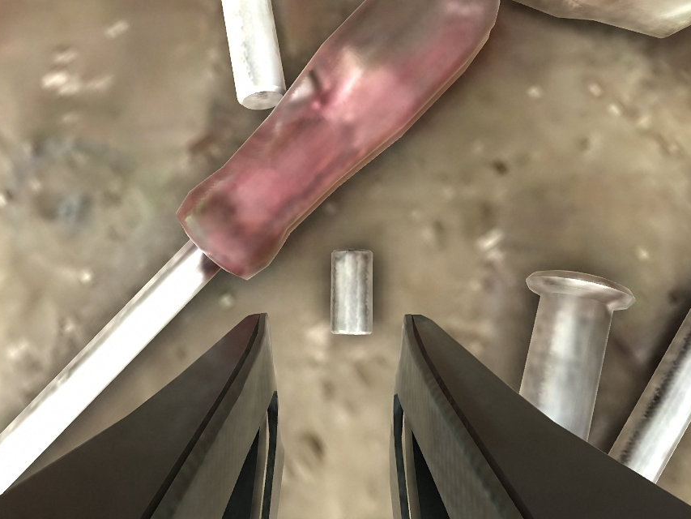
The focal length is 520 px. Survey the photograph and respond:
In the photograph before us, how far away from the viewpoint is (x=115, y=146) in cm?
13.3

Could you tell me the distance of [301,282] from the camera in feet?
0.421

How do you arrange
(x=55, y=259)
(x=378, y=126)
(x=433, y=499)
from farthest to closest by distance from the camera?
1. (x=55, y=259)
2. (x=378, y=126)
3. (x=433, y=499)

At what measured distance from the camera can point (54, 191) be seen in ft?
0.432

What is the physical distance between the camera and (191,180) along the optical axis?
0.433ft

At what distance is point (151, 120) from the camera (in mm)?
134

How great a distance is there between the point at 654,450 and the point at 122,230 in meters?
0.132

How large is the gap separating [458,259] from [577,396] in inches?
1.58

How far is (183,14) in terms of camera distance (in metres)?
0.138

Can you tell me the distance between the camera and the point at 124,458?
39 mm

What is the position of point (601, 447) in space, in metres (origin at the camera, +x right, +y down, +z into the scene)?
(0.059, 0.043, 0.122)

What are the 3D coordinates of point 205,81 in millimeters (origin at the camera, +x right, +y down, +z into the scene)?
(-37, -47, 135)

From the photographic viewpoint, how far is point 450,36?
4.27 inches

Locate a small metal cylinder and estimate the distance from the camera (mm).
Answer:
[346,315], 117 mm

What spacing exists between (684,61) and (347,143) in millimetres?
91

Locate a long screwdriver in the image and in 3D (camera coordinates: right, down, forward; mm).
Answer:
(413,44), at (14, -44, 106)

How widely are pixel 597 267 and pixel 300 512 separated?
91 millimetres

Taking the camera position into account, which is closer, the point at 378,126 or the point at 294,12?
the point at 378,126

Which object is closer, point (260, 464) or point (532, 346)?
point (260, 464)
